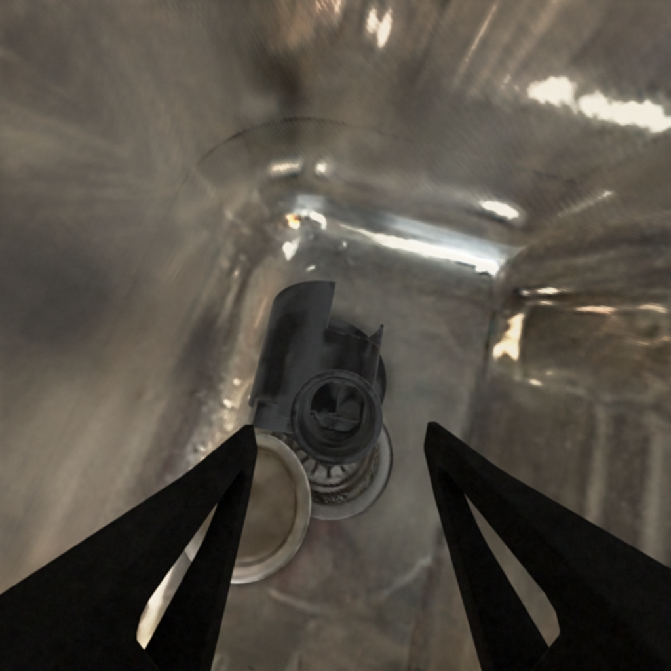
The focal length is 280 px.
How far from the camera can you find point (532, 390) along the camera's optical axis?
20.1 centimetres

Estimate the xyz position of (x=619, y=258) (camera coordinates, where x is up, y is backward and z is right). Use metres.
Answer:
(0.051, -0.185, 0.188)

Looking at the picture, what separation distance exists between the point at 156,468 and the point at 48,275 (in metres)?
0.153

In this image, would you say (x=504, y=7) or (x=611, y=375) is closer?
(x=504, y=7)

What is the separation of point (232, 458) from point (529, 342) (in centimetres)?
22.2

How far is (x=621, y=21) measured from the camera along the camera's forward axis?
0.343 ft

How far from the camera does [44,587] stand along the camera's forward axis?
0.137 ft

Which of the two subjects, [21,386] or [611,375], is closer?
[21,386]

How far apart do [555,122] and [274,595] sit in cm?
33.6

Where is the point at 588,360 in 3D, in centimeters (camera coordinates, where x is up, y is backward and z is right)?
(-1.7, -18.6, 16.8)

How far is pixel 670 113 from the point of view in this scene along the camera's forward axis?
0.124 metres

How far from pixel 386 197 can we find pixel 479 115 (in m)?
0.082

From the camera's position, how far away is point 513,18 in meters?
0.112

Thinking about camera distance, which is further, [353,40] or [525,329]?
[525,329]

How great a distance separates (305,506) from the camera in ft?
0.672

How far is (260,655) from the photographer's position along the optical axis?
193 millimetres

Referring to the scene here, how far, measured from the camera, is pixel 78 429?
14.7 cm
